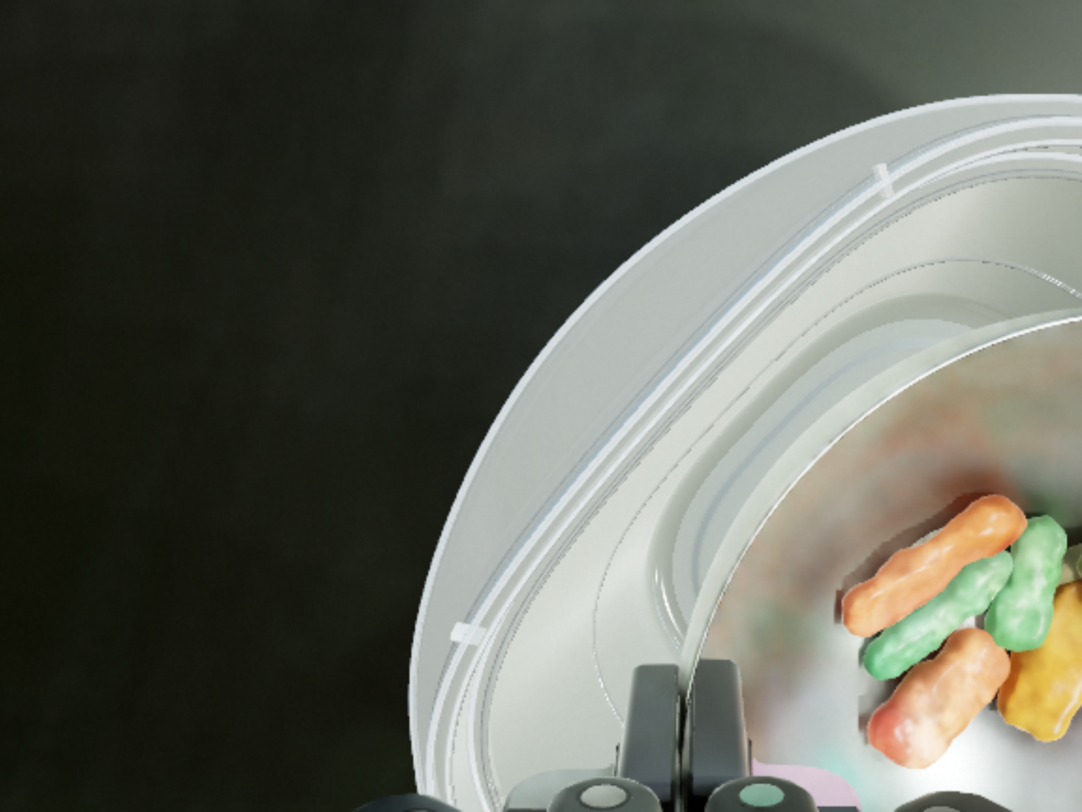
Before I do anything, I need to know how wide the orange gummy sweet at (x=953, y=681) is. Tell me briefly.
Something like 1.5 cm.

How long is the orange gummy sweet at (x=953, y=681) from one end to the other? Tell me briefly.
It's 2.9 cm long.

